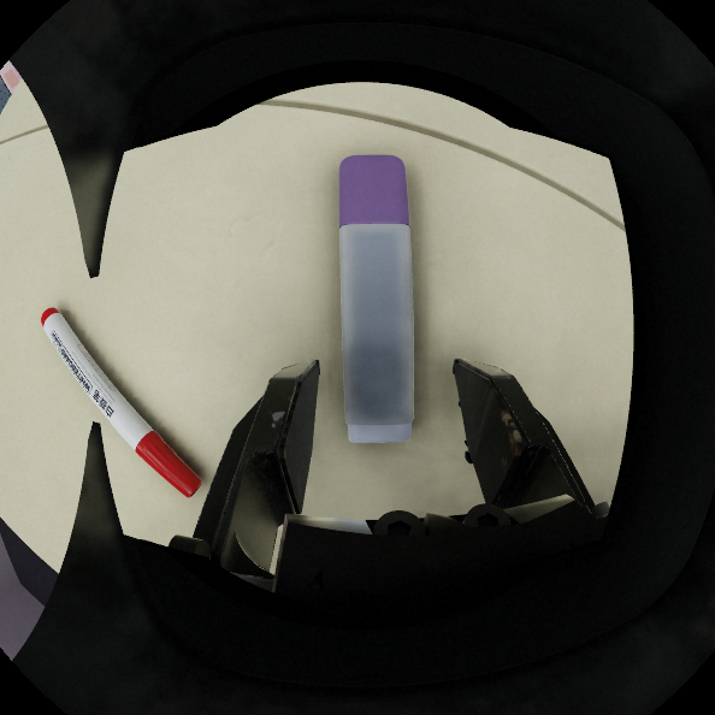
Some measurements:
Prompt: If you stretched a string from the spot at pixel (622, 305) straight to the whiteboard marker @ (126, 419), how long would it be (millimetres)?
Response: They're about 257 millimeters apart.

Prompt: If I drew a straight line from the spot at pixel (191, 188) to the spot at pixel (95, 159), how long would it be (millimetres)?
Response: 150 millimeters

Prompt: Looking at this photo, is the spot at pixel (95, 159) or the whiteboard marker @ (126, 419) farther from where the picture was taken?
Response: The whiteboard marker @ (126, 419), I'd say.

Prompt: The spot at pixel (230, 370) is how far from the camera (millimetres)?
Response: That's 131 millimeters.

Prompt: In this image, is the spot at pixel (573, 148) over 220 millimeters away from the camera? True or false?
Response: False

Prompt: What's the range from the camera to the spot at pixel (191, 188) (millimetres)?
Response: I'd estimate 124 millimeters.

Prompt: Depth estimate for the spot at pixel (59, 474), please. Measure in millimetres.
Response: Depth: 141 millimeters.

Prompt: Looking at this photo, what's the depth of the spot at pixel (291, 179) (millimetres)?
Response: About 123 millimeters.

